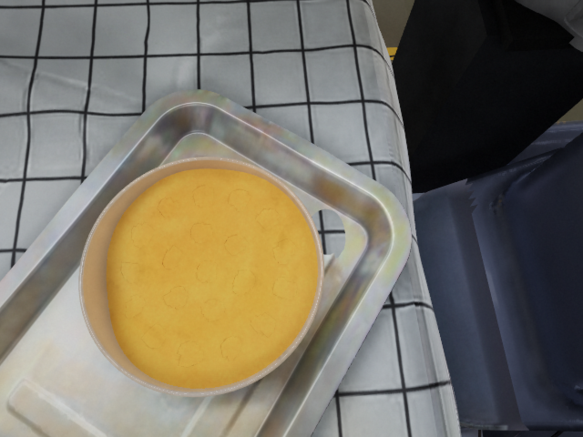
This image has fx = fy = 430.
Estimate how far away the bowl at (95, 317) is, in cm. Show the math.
Physical size ~ 11.5 cm
Opposite edges: (201, 156), (201, 396)
Size in the image = 396 - 156 = 240 px
Distance from the camera = focal length * physical size / size in the image = 430 * 11.5 / 240 = 20.6 cm
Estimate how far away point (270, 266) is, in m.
0.211
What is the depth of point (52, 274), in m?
0.245
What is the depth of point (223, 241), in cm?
21.5
